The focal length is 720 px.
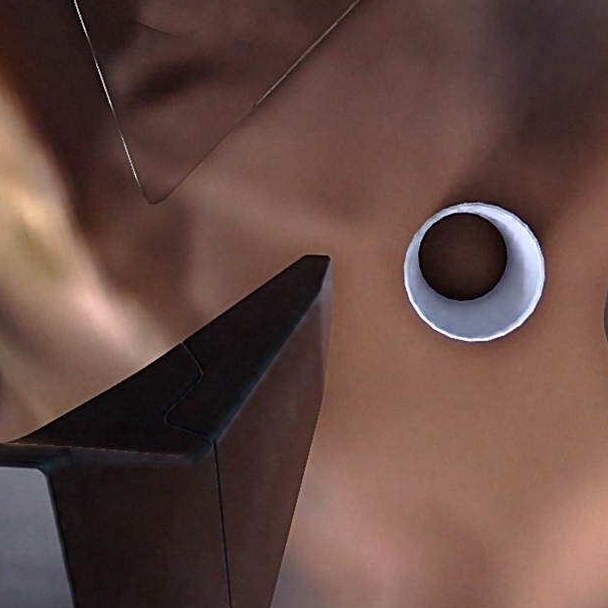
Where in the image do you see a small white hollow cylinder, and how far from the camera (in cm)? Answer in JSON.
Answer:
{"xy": [489, 322], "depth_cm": 11.8}

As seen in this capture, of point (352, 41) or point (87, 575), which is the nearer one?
point (87, 575)

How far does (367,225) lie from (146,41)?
0.166 ft

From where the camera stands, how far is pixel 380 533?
0.139m

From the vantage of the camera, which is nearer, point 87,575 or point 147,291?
point 87,575

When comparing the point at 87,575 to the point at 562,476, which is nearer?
the point at 87,575

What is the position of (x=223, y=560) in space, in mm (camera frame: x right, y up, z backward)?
(-7, -22, -70)

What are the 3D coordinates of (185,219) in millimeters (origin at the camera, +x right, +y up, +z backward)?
(-21, 16, -131)

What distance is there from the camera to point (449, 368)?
0.133 m

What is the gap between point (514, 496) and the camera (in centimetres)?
13.6

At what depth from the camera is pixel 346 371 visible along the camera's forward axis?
0.134 m

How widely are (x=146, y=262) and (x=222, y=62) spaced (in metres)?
0.039

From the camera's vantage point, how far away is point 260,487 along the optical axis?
3.10 inches

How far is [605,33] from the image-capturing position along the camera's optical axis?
0.118 metres

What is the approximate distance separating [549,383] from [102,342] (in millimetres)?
82

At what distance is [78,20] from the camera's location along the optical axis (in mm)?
128

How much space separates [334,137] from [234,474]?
0.240ft

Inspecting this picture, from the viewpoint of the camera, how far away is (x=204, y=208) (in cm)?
13.1
